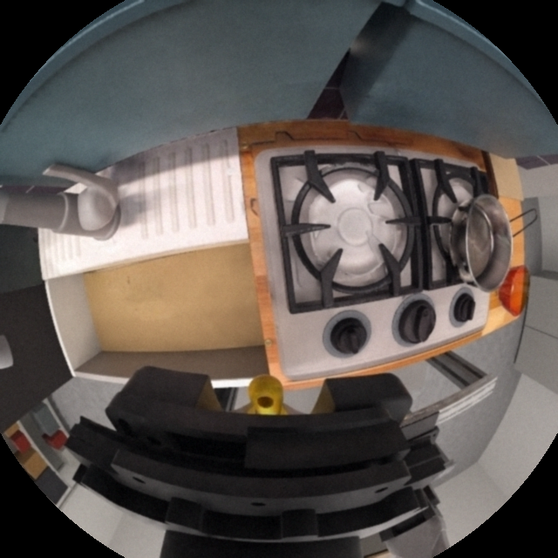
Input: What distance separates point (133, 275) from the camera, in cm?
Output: ~29.1 cm
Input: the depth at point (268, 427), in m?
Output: ~0.032 m
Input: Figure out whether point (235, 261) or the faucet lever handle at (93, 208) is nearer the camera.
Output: the faucet lever handle at (93, 208)
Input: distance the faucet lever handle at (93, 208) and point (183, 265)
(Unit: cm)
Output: ~16.6 cm
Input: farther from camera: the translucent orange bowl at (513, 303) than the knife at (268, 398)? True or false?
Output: true
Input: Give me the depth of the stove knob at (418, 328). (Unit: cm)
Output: ~18.9 cm
